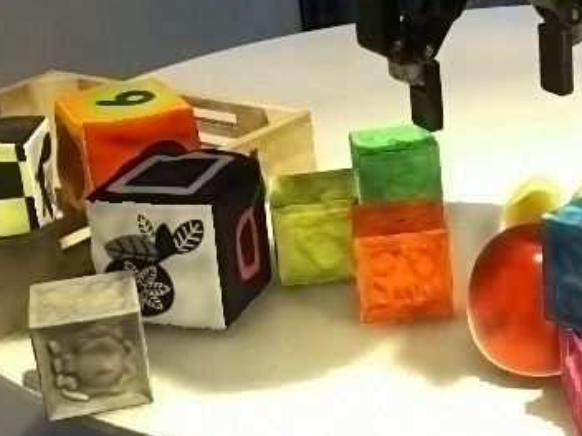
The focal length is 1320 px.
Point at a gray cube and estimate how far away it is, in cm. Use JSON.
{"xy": [108, 331], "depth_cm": 66.0}
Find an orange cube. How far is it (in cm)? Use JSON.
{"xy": [399, 243], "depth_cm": 73.4}
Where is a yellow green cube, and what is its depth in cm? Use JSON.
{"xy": [305, 258], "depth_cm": 79.9}
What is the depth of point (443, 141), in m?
1.03
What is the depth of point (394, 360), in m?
0.71
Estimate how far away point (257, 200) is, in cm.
77.8
